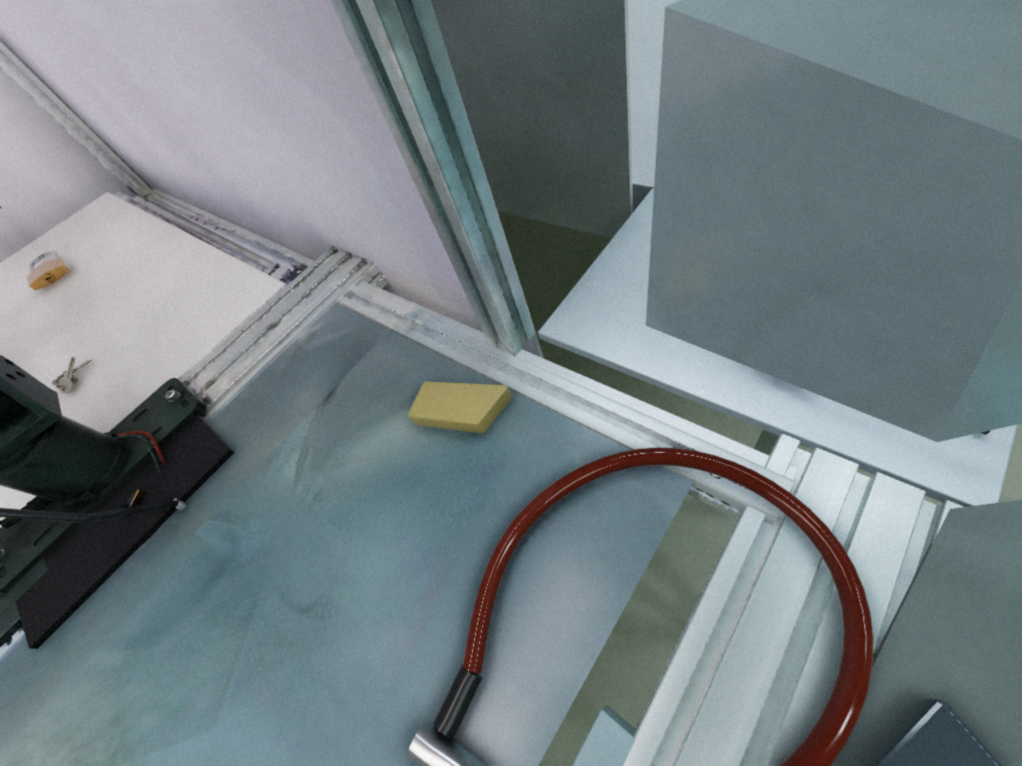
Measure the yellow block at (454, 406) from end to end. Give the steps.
True size ~ 7.0 cm
Edges: (412, 405), (502, 409)
Size in pixels = sqrt((502 - 412)**2 + (409 - 405)**2) = 90 px
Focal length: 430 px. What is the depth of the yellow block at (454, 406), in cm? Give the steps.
Distance from the camera = focal length * true size / size in pixels = 430 * 7.0 / 90 = 33.4 cm
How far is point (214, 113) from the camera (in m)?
0.429
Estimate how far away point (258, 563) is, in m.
0.303
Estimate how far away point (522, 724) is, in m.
0.215
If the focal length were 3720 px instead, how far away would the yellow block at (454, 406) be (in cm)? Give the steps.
Distance from the camera = focal length * true size / size in pixels = 3720 * 7.0 / 90 = 289.3 cm
